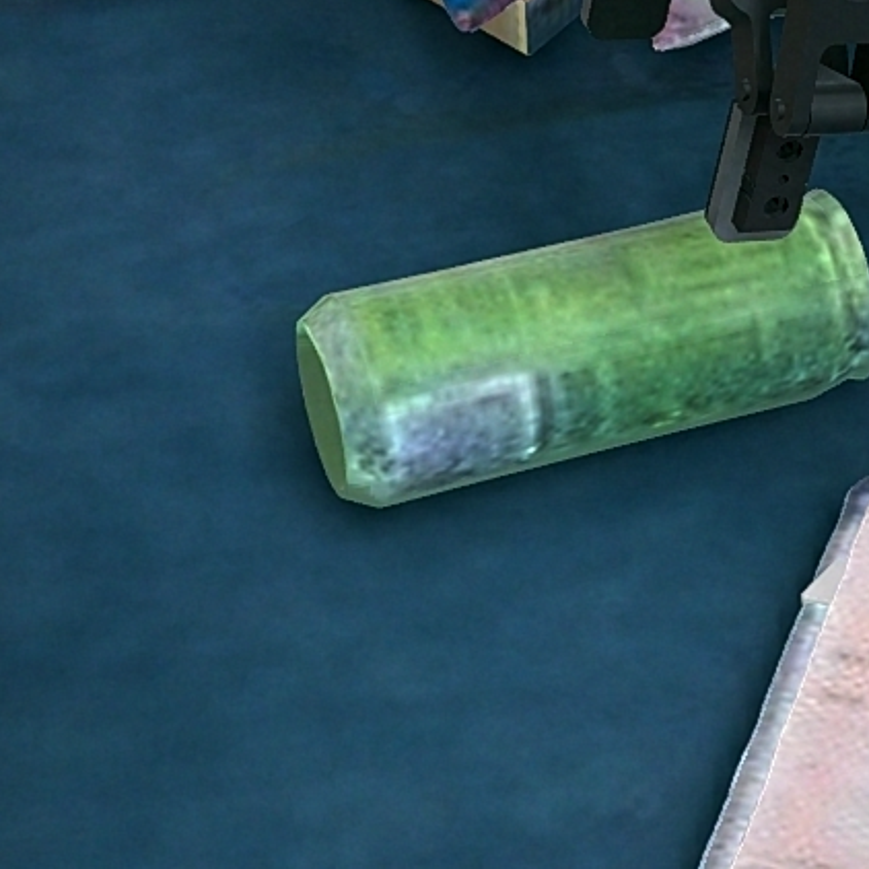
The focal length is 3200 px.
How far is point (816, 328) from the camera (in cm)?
83.8
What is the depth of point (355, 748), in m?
0.784
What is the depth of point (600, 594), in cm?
82.0
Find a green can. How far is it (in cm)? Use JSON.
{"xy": [694, 353], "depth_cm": 83.0}
